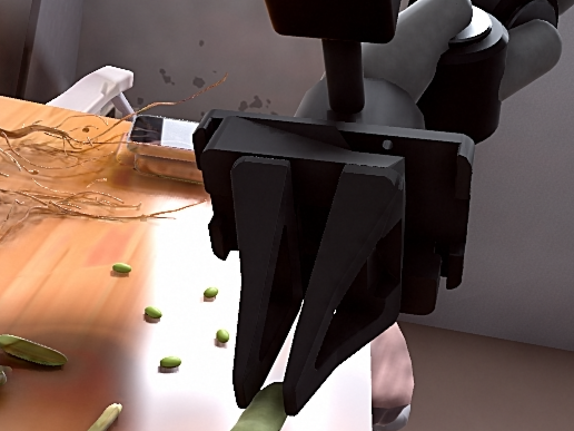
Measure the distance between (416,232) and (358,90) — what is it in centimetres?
5.8

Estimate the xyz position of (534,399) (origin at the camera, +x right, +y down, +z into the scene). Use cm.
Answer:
(56.0, 41.6, 174.6)

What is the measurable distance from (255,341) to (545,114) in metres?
1.612

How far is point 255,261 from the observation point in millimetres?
251

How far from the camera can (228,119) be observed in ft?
0.957

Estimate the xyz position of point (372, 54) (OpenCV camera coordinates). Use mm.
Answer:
(35, -66, 327)

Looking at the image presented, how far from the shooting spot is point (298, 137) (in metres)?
0.285

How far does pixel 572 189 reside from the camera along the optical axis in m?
1.786

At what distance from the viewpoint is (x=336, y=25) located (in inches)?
10.20

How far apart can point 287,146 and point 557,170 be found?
1616mm

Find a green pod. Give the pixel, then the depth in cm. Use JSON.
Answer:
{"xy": [269, 403], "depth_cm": 23.6}

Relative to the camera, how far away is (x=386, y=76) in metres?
0.323

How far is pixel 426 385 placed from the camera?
68.16 inches

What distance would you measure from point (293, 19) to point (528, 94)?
5.088 ft

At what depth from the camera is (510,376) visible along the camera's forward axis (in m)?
1.813
